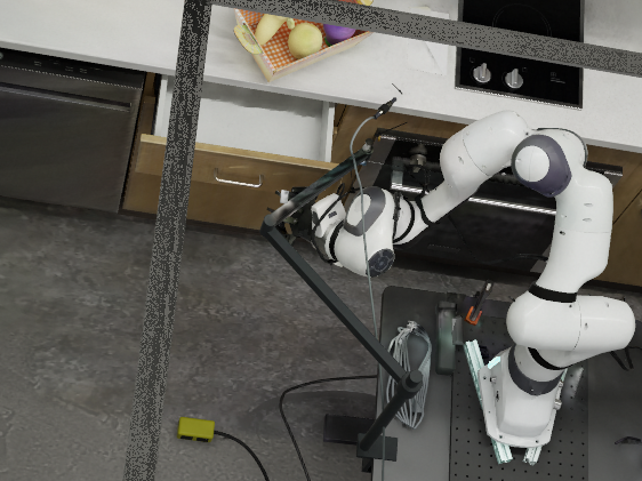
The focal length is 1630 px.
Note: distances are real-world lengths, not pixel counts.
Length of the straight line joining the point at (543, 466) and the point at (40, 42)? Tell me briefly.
I'd say 4.6 feet.
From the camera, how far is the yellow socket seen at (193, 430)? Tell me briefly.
It's roughly 13.4 feet from the lens.
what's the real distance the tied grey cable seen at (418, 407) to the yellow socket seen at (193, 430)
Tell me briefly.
Roughly 2.7 feet.
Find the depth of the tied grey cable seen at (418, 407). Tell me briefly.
It's roughly 11.3 feet from the lens.
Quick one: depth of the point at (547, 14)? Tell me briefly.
Approximately 12.4 feet.
